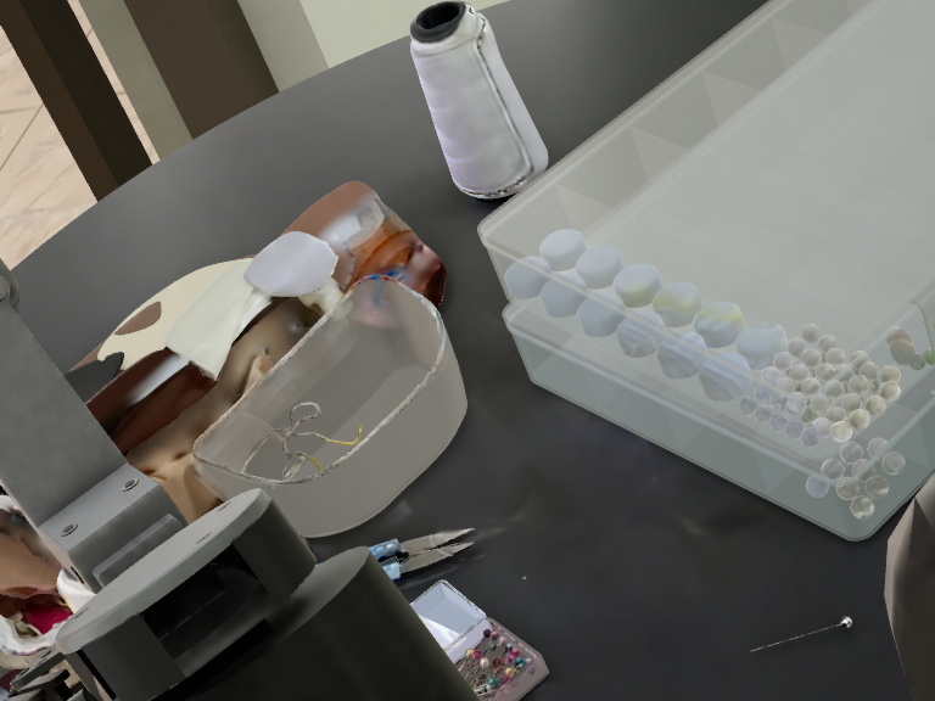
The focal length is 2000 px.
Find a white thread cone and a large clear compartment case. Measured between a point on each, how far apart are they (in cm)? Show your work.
White thread cone: at (479, 77), depth ≈ 105.1 cm
Large clear compartment case: at (651, 408), depth ≈ 89.1 cm
Gap in the image plane ≈ 18.6 cm
Depth gap = 105.1 - 89.1 = 16.0 cm
Total distance = √(gap in the image plane² + depth gap²) = √(18.6² + 16.0²) = 24.5 cm
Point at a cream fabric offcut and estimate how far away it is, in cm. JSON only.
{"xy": [200, 334], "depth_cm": 98.2}
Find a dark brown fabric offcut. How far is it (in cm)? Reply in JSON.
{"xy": [126, 419], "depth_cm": 94.9}
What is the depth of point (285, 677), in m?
0.444
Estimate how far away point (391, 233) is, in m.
1.058
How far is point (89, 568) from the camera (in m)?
0.509
